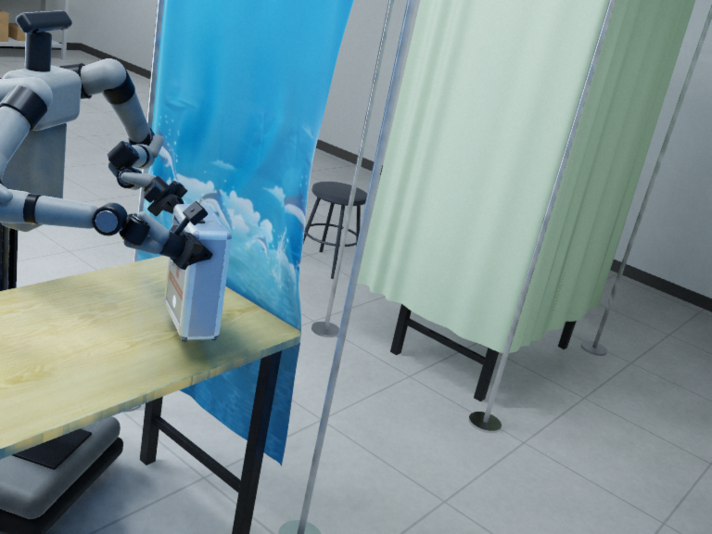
How far is the point at (568,198) to the point at (235,406)?
(A) 1.6 meters
(B) 3.4 meters
A
When you look at this photo, can you tell me which of the two, the point at (397,277) or the point at (264,279), is positioned farther away from the camera that took it?
(A) the point at (264,279)
(B) the point at (397,277)
B
Next: the point at (552,287) or the point at (235,406), which is closer to the camera?
(A) the point at (552,287)
(B) the point at (235,406)
B
What is the depth value of the point at (568,198)?
(A) 3.2 meters
(B) 6.3 meters
A
Distance, the point at (472,485) to the point at (264,279)?
(A) 3.7 meters
(B) 2.1 meters
(C) 1.2 meters
C
Estimate how far the point at (397,277) lies from the point at (552,287) in the physical scene.
(A) 0.4 meters
(B) 0.7 meters
(C) 1.1 meters
(D) 0.3 meters
B
What depth does the camera see the point at (472,485) at?
(A) 1.8 meters
(B) 2.9 meters
(C) 0.7 meters
(D) 1.1 meters
B
